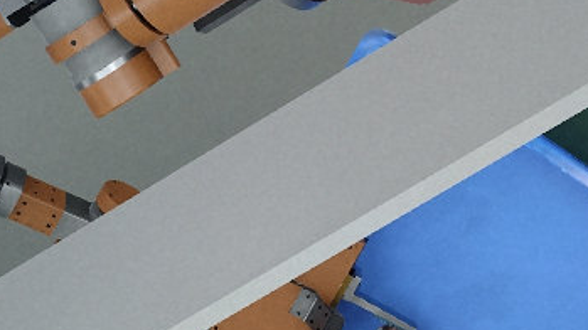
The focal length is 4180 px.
what is distance of the spot at x=507, y=278 to the camera
Measure in m. Use a full sentence.
In this image, the depth of the spot at x=507, y=278 is roughly 3.93 meters.
Depth reading at the spot at x=197, y=179? Measure in m. Use a full sentence.
Along the camera's viewing axis, the spot at x=197, y=179 is 2.71 meters out.
closer to camera: the spot at x=147, y=85 or the spot at x=496, y=86? Use a full sentence.
Of the spot at x=147, y=85 and the spot at x=496, y=86, the shallower in depth is the spot at x=496, y=86.
How far back from the lens is the spot at x=29, y=202? Measure in m. Use a full sentence.
In this image, the depth of the spot at x=29, y=202 is roughly 3.89 meters.
Can you tell how far the spot at x=261, y=261 is from the camera? Measure in m. Answer in a sentence.
The distance between the camera and the spot at x=261, y=261 comes out to 2.68 meters.
Checking: how far is the spot at x=245, y=244 from my camera right now? Measure in m. Use a full sentence.
The spot at x=245, y=244 lies at roughly 2.69 meters from the camera.
